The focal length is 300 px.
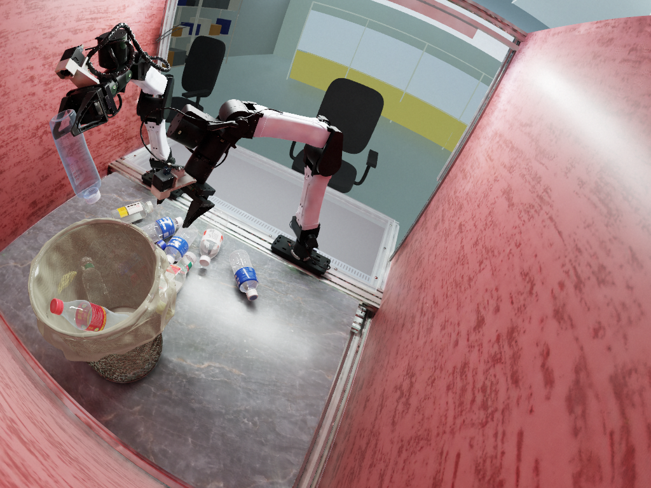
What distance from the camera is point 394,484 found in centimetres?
30.0

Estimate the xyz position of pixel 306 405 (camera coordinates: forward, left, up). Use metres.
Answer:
(0.642, 0.047, -0.392)

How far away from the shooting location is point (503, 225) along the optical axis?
1.305ft

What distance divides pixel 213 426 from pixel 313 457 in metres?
0.254

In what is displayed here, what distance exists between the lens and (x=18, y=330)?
44.5 cm

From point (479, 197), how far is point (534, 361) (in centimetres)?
40.5

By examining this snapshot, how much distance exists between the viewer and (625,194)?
16.6cm

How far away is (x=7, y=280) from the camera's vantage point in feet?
1.650

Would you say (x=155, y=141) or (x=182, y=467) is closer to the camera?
(x=182, y=467)

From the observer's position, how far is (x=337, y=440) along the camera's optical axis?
0.613 meters

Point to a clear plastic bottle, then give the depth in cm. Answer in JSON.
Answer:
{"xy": [217, 227], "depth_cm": 88.3}

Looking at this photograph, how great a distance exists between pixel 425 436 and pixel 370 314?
0.676 meters

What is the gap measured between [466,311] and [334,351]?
47.1 cm

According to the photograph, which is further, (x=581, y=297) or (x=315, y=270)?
(x=315, y=270)

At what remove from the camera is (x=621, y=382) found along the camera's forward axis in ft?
0.366

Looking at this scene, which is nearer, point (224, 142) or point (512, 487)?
point (512, 487)

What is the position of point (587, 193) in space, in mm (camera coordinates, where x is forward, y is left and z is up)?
(225, -280, 54)

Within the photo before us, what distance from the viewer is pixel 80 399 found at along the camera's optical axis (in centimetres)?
43.5

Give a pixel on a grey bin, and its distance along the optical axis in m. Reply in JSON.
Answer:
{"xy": [142, 373], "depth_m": 0.528}
